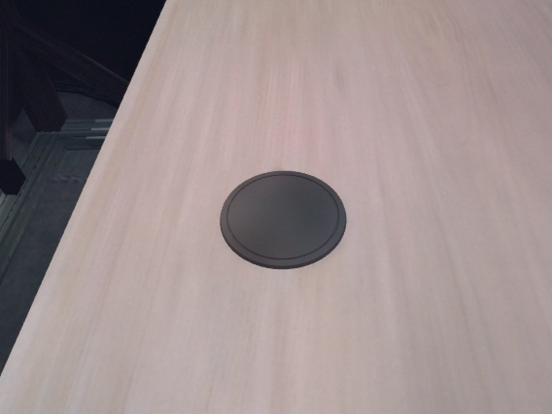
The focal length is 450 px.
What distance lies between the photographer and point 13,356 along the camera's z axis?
142 millimetres

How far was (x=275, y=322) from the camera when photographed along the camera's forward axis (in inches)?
5.82

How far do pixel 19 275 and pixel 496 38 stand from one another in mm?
966

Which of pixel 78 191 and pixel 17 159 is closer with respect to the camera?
pixel 78 191

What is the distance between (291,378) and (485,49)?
0.212m

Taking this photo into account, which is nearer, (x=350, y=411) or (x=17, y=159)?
(x=350, y=411)

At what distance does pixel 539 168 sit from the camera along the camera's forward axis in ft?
0.626

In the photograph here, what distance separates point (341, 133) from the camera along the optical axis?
0.210 metres

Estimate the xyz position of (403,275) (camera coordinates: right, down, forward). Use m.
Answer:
(0.044, 0.024, 0.158)

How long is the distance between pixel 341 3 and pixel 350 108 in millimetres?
114

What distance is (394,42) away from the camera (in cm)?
26.2

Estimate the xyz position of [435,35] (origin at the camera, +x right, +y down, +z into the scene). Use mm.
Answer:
(92, -99, 265)

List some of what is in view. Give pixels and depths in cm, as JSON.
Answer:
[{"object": "cable grommet", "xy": [279, 233], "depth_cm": 16.9}]

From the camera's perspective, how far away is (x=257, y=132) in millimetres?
213

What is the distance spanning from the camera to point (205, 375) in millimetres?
136

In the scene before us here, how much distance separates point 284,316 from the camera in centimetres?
14.9

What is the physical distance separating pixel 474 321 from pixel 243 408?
0.078 meters

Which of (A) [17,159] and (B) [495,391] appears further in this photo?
(A) [17,159]
